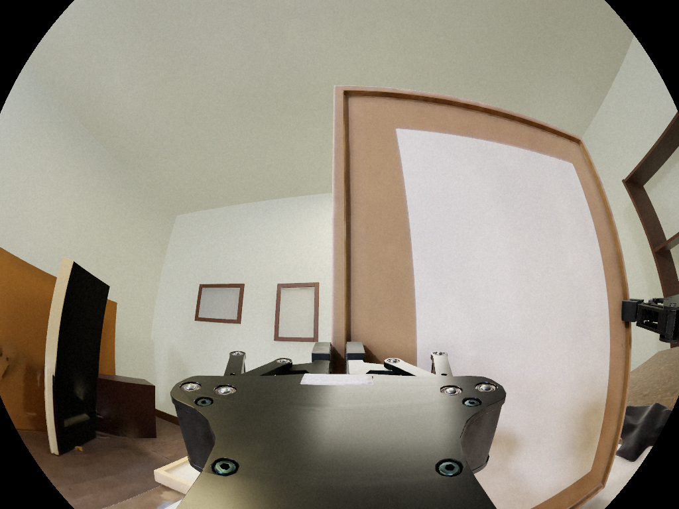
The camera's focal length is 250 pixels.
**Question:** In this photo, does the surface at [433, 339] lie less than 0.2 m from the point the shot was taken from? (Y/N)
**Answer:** Y.

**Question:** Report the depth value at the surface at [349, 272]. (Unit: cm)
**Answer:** I'd say 13.1 cm.

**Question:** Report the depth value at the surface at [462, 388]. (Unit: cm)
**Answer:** I'd estimate 5.6 cm.

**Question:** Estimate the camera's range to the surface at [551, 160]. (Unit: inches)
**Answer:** 6.3 in or so.

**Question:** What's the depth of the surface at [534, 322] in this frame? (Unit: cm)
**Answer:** 12.3 cm, roughly.

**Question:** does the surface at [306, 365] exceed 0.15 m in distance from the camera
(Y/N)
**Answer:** N.

